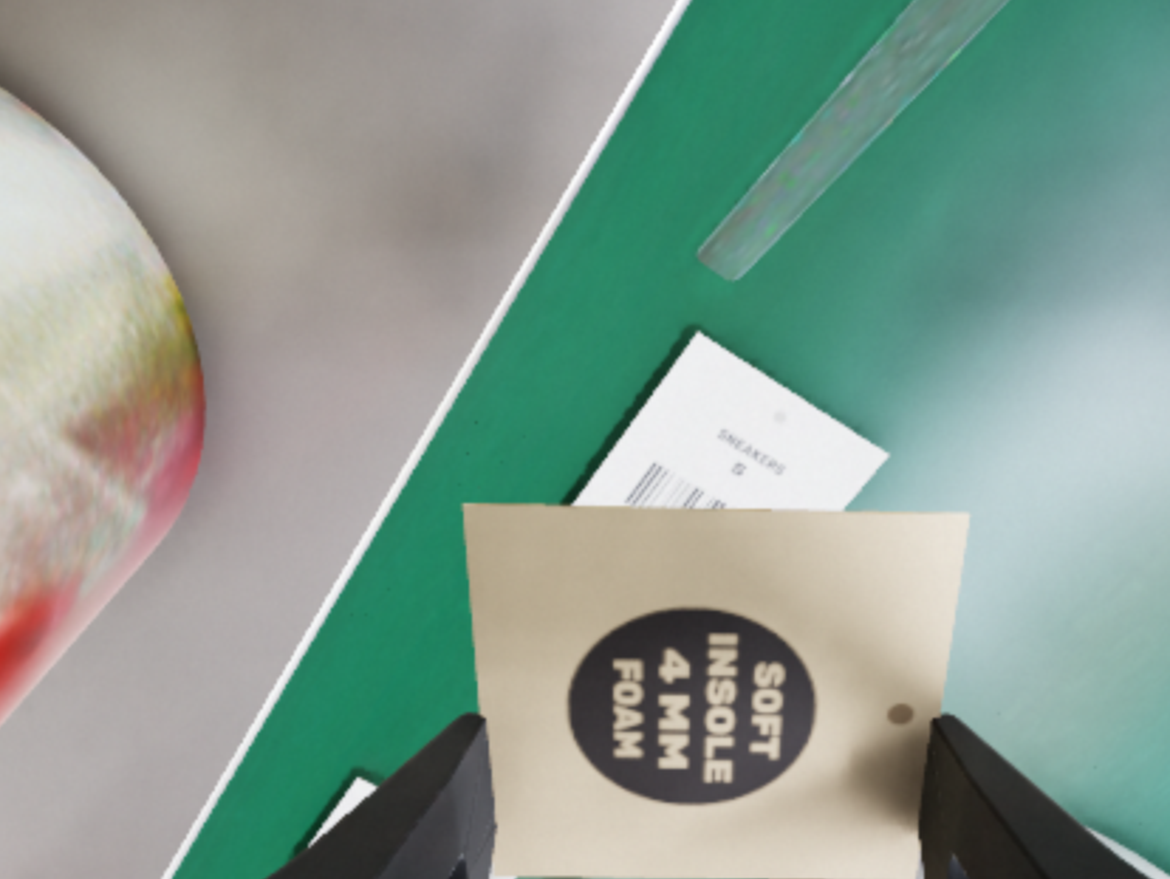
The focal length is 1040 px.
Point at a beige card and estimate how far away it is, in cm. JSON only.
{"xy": [690, 724], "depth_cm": 10.9}
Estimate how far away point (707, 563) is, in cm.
10.1
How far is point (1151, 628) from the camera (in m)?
0.232
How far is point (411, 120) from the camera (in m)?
0.162
